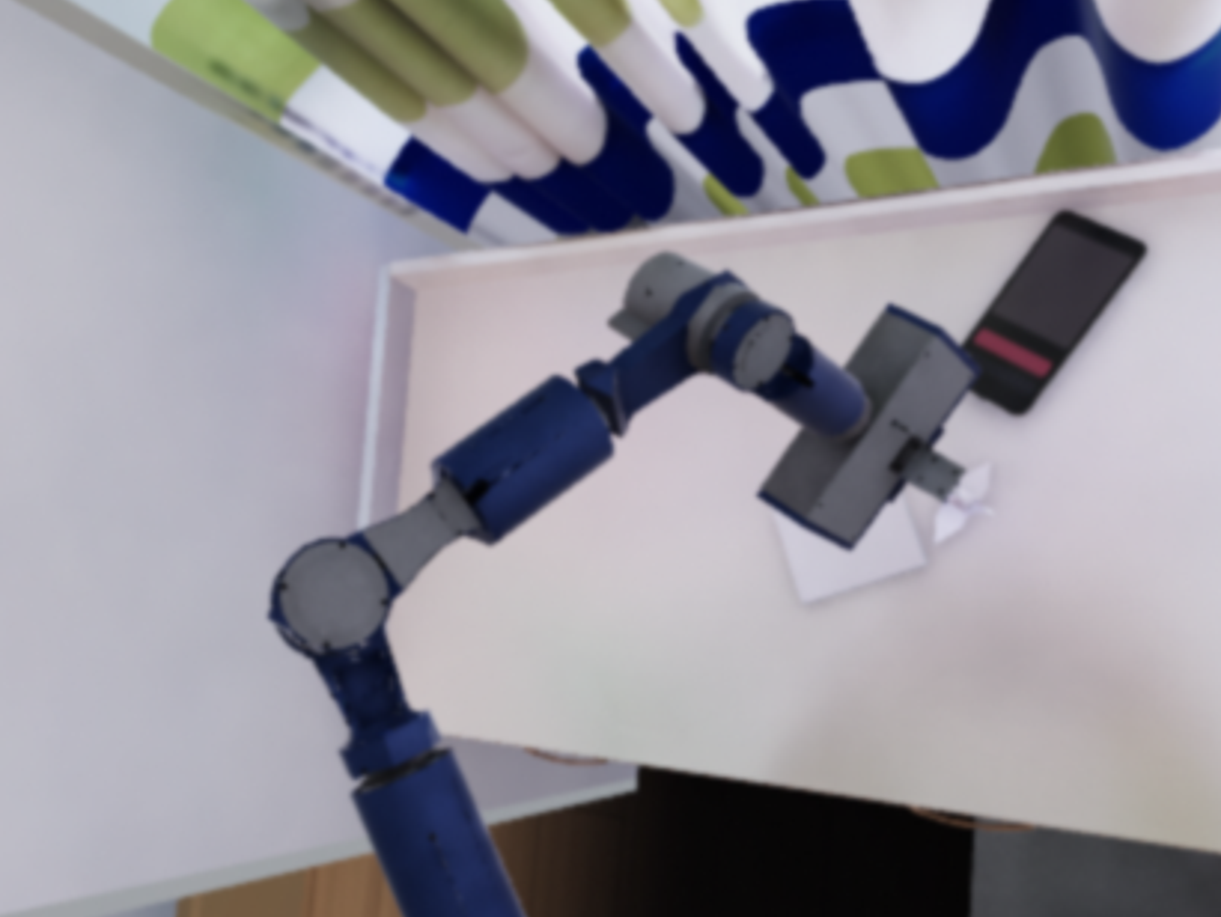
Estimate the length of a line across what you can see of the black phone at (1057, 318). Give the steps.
Actual size ≈ 7.6 cm
Edges: (1007, 281), (1085, 339)
Size in the image = √((1085 - 1007)² + (339 - 281)²) = 97 px
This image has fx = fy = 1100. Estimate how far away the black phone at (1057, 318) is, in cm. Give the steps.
Distance from the camera = focal length · actual size / size in the image = 1100 · 7.6 / 97 = 86.2 cm
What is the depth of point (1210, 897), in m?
1.102
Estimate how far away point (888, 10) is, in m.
0.834
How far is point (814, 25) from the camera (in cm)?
102.5
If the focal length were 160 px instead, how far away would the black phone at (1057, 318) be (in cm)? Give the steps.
Distance from the camera = focal length · actual size / size in the image = 160 · 7.6 / 97 = 12.5 cm
